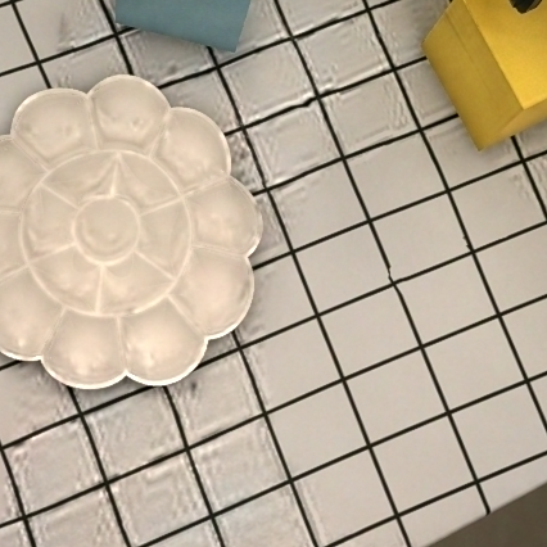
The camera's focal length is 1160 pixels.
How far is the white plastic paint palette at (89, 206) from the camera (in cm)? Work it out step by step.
Physical size ~ 17.8 cm
Endpoints: (34, 93), (175, 381)
Size in pixels = sqrt((175 - 34)**2 + (381 - 93)**2) = 321 px
Depth = focal length * physical size / size in pixels = 1160 * 17.8 / 321 = 64.3 cm
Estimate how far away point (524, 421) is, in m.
0.646
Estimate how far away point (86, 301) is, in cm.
63.5
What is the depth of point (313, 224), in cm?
65.5
